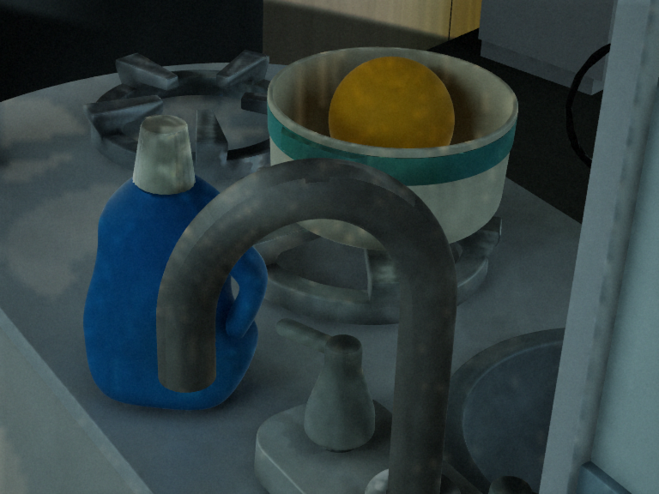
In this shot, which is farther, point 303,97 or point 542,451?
point 303,97

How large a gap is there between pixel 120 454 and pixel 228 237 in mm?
171

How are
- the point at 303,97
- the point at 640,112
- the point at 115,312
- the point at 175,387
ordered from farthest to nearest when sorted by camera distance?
the point at 303,97
the point at 115,312
the point at 175,387
the point at 640,112

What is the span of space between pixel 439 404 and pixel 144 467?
14.1 centimetres

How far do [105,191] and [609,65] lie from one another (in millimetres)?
514

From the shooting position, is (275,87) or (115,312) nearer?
(115,312)

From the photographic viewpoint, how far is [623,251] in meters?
0.298

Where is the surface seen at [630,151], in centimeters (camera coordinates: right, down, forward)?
(6.2, -2.0, 28.4)

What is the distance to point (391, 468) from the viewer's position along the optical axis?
1.654 ft

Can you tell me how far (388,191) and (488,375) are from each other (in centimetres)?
21.1

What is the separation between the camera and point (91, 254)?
2.306 feet

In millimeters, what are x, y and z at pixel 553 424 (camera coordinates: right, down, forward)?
(53, 42, 326)

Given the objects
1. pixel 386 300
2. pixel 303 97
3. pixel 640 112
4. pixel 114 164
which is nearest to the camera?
pixel 640 112

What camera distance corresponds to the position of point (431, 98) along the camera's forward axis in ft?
2.263

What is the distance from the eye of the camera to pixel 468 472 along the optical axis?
1.846ft

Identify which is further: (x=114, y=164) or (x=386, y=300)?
(x=114, y=164)

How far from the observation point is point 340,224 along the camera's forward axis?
654 mm

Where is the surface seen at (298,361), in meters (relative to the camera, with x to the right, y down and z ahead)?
(-0.014, 0.052, 0.629)

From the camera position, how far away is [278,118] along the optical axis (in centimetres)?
65.5

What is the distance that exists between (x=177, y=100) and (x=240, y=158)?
110 millimetres

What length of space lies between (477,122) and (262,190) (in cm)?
31.3

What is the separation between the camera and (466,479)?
0.537 m

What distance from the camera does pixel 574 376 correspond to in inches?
12.40
